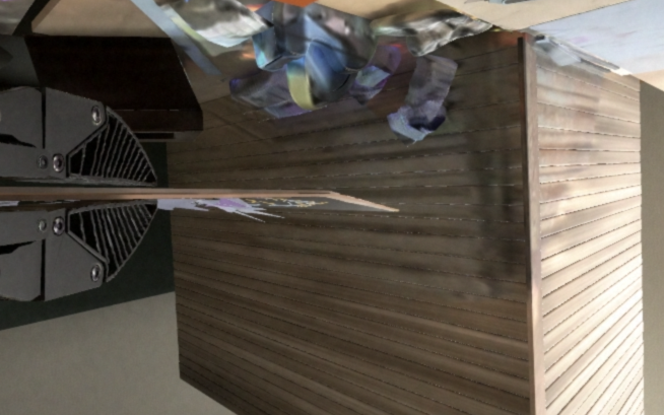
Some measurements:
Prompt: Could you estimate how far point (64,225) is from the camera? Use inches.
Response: 4.8 in.

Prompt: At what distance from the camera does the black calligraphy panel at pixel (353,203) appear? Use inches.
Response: 14.1 in.

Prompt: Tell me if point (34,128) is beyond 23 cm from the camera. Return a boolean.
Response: False

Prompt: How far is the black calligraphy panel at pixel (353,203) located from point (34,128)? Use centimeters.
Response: 26.6 cm.

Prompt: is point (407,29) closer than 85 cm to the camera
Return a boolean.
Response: True

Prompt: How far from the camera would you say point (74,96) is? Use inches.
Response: 4.9 in.

